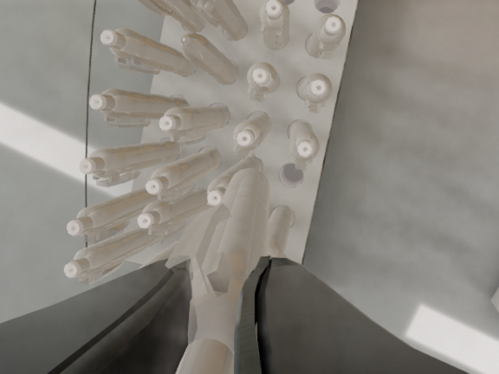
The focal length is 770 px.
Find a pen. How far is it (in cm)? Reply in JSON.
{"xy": [128, 106], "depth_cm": 23.3}
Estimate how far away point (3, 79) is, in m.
0.358
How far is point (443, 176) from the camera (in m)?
0.350
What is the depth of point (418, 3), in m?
0.346
